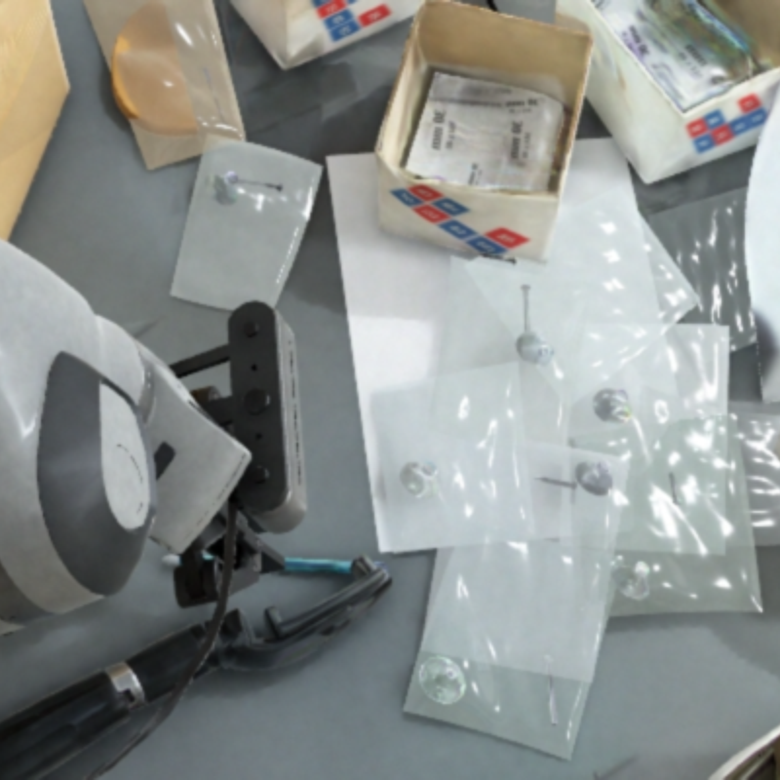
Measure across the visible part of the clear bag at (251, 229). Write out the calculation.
True size ≈ 7.9 cm
Edges: (189, 214), (300, 241)
Size in pixels = √((300 - 189)² + (241 - 214)²) = 114 px
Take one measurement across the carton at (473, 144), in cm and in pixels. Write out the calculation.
True size ≈ 16.3 cm
Edges: (452, 247), (502, 13)
Size in pixels = √((502 - 452)² + (247 - 13)²) = 239 px
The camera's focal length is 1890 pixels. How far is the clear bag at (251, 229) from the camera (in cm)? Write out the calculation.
Depth = focal length × true size / size in pixels = 1890 × 7.9 / 114 = 131.0 cm
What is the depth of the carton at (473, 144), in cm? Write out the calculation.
Depth = focal length × true size / size in pixels = 1890 × 16.3 / 239 = 128.9 cm
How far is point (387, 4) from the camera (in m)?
1.37
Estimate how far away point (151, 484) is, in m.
0.88
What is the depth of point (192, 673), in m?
1.04
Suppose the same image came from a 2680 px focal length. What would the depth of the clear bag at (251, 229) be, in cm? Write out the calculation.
Depth = focal length × true size / size in pixels = 2680 × 7.9 / 114 = 185.7 cm
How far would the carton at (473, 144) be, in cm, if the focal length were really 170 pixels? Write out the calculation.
Depth = focal length × true size / size in pixels = 170 × 16.3 / 239 = 11.6 cm
